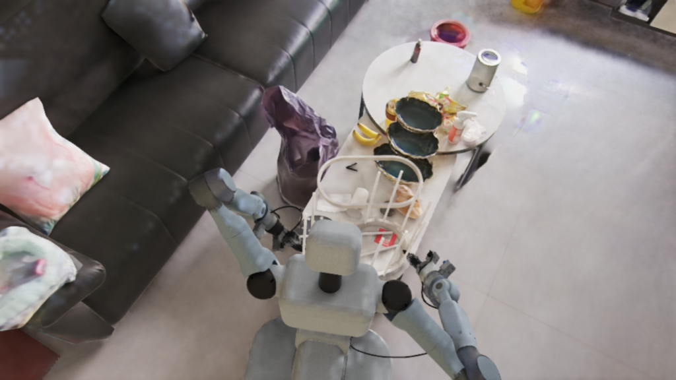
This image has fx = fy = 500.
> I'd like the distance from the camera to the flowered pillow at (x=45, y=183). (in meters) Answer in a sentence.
In this image, the depth of the flowered pillow at (x=45, y=183) is roughly 1.97 m.
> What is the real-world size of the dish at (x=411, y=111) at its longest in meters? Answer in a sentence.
The length of the dish at (x=411, y=111) is about 0.20 m.
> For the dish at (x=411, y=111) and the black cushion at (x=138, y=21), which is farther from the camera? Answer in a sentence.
Between the black cushion at (x=138, y=21) and the dish at (x=411, y=111), the one that lies farther from the camera is the black cushion.
